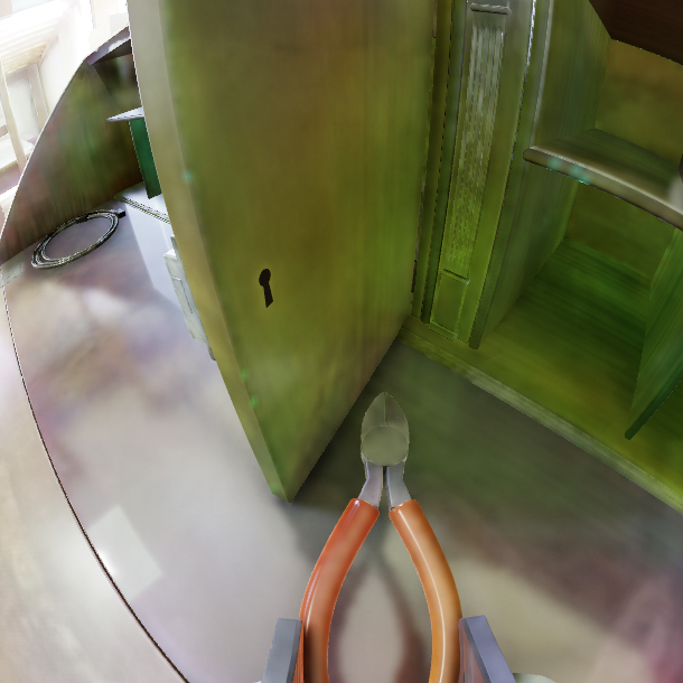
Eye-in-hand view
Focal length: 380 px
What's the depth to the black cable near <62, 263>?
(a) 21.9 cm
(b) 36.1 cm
b
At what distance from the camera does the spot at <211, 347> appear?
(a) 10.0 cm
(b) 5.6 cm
a
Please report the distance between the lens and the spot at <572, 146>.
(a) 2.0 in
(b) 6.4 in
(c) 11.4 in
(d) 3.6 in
b
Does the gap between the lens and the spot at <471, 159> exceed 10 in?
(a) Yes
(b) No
b
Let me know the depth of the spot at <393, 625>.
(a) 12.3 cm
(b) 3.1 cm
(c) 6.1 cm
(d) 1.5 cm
a
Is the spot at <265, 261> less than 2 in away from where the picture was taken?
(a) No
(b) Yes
a
